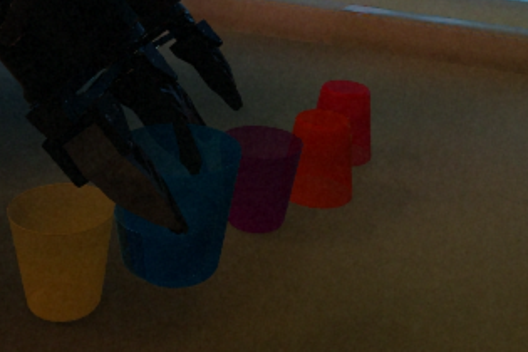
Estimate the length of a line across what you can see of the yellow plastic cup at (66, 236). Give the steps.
Actual size ≈ 10.3 cm
Edge pixels: (55, 184), (84, 316)
Size in the image = √((84 - 55)² + (316 - 184)²) = 135 px
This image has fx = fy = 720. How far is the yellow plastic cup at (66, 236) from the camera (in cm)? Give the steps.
Depth = focal length · actual size / size in the image = 720 · 10.3 / 135 = 54.9 cm
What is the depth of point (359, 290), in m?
0.60
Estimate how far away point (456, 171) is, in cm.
82.9
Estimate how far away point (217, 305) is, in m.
0.57
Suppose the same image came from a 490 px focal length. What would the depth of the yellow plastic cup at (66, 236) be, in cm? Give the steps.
Depth = focal length · actual size / size in the image = 490 · 10.3 / 135 = 37.4 cm
